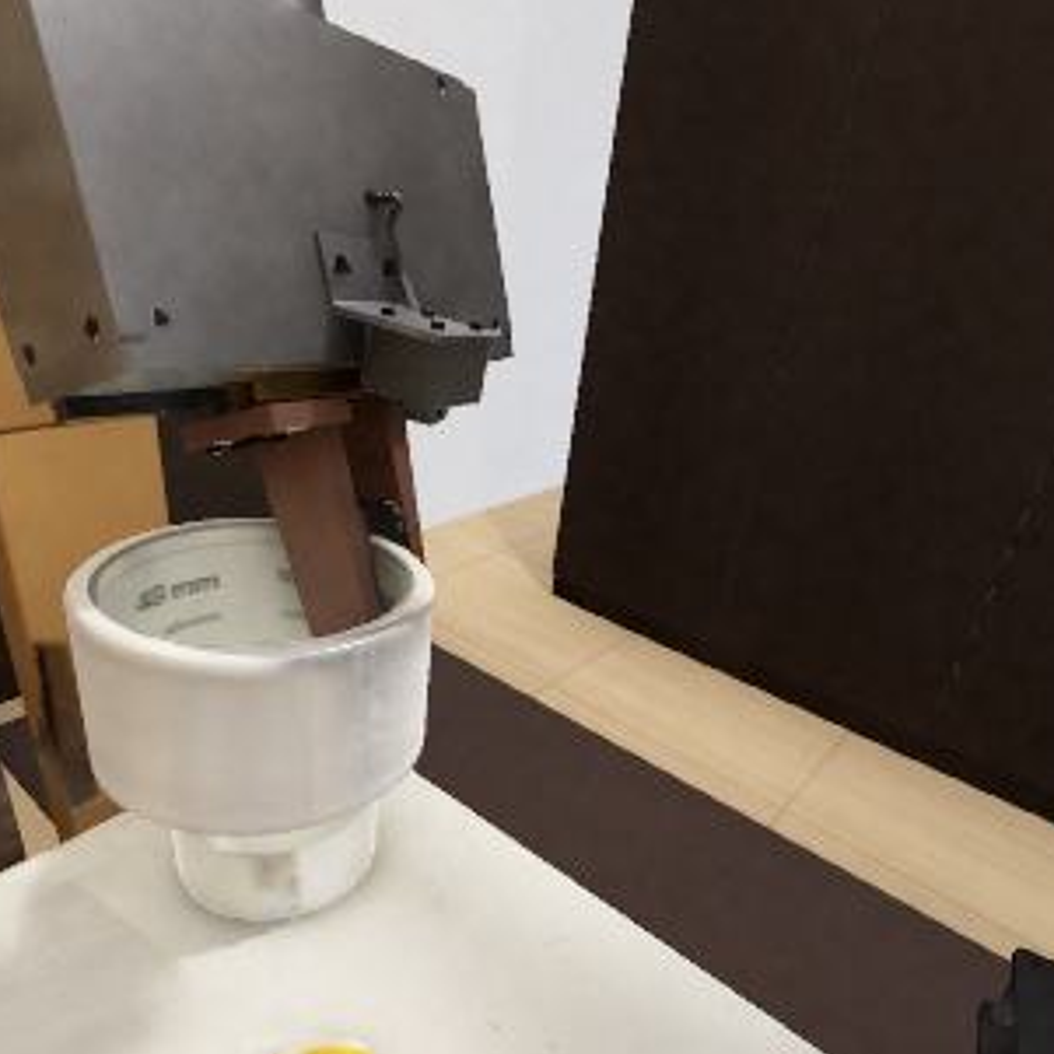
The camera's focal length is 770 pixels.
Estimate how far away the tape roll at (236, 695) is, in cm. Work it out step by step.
Actual size ≈ 8.1 cm
Opposite edges: (77, 677), (427, 677)
Size in the image = 427 - 77 = 350 px
Depth = focal length · actual size / size in the image = 770 · 8.1 / 350 = 17.8 cm
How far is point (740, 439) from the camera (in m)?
1.758
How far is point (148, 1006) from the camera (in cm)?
33.5
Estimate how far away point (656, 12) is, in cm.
159.4
